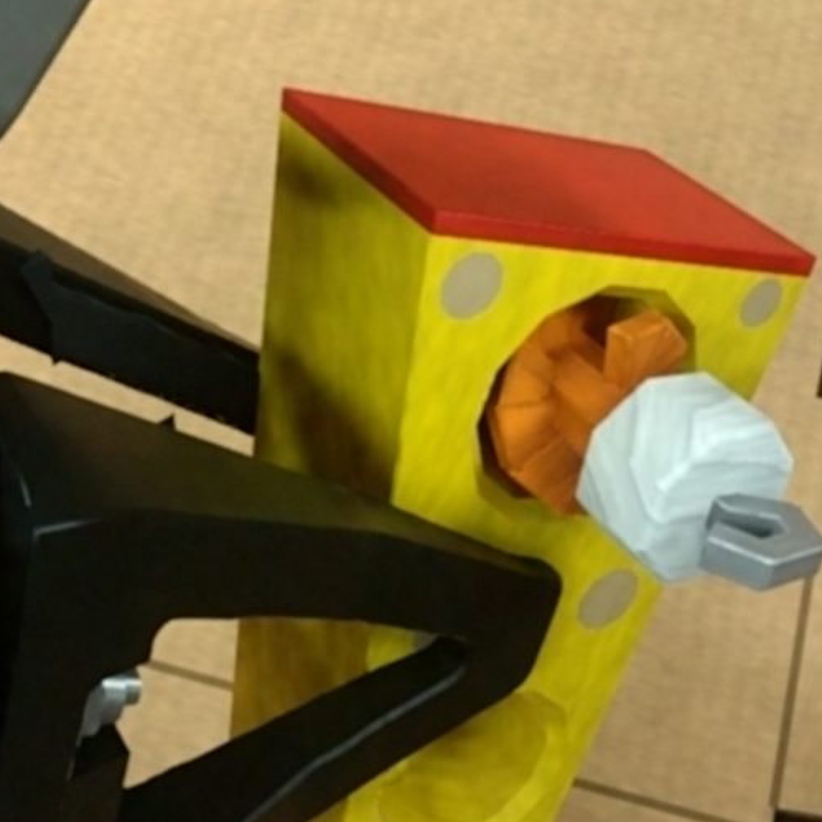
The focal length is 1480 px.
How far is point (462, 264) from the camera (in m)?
0.14
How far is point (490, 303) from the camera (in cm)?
14.3
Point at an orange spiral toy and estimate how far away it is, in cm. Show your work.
Pixel: (567, 425)
Edges: (603, 531), (730, 390)
Apparent size = sqrt((730 - 603)**2 + (531 - 390)**2) = 190 px
True size ~ 1.9 cm
Distance from the camera = focal length * true size / apparent size = 1480 * 1.9 / 190 = 14.8 cm
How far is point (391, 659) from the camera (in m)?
0.17
